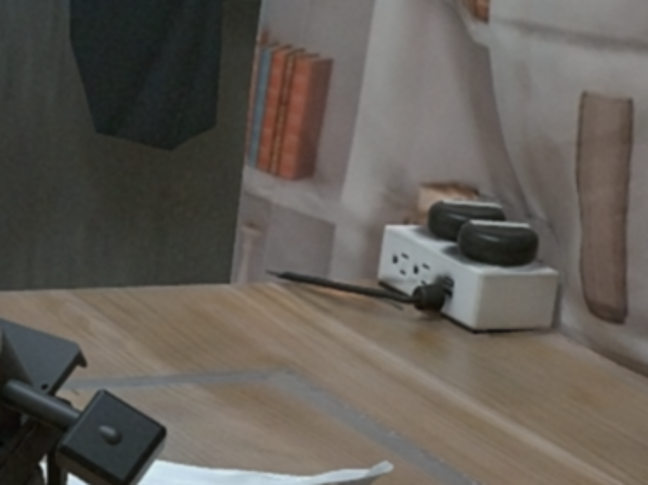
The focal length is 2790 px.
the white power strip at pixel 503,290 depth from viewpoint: 2.04 meters
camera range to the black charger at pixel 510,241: 2.04 meters
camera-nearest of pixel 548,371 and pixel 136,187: pixel 548,371
